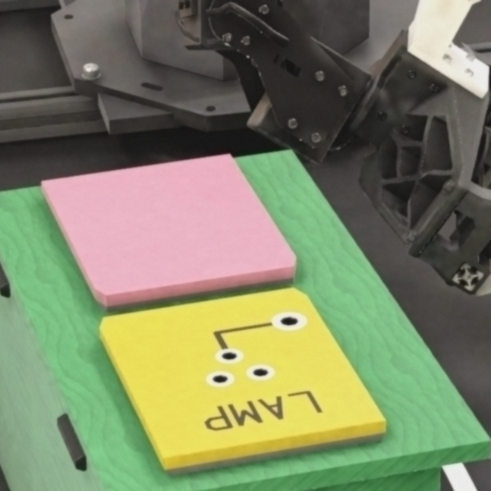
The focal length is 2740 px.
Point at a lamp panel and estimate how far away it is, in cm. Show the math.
Location: (207, 385)
Endpoints: (129, 397), (348, 360)
Apparent size = √((348 − 129)² + (397 − 360)²) = 222 px
Physical size ≈ 8.1 cm
Depth = focal length × physical size ÷ apparent size = 2740 × 8.1 ÷ 222 = 100.0 cm
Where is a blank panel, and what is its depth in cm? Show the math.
Location: (187, 202)
Endpoints: (69, 247), (270, 216)
Apparent size = √((270 − 69)² + (247 − 216)²) = 203 px
Physical size ≈ 8.1 cm
Depth = focal length × physical size ÷ apparent size = 2740 × 8.1 ÷ 203 = 109.3 cm
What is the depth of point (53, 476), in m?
1.038
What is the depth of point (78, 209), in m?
1.093
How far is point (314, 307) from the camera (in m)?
1.037
